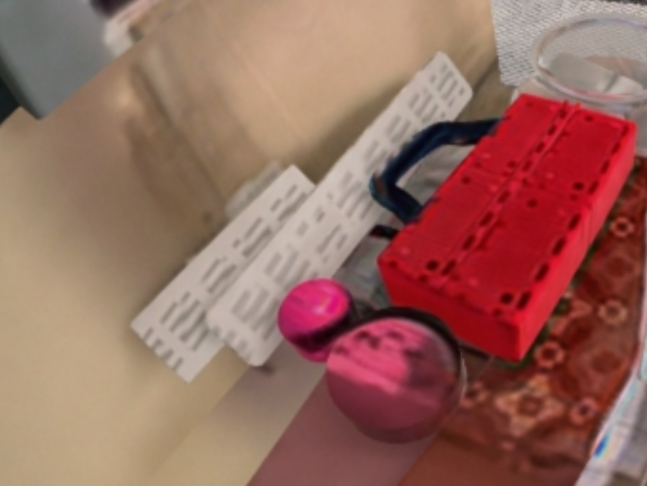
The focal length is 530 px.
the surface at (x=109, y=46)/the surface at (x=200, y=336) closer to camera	The surface at (x=109, y=46)
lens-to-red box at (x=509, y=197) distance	13 inches
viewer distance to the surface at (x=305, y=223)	14 inches
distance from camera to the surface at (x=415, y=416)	11 inches
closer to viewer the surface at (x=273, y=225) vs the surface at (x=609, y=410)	The surface at (x=609, y=410)
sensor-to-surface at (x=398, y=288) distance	13 inches
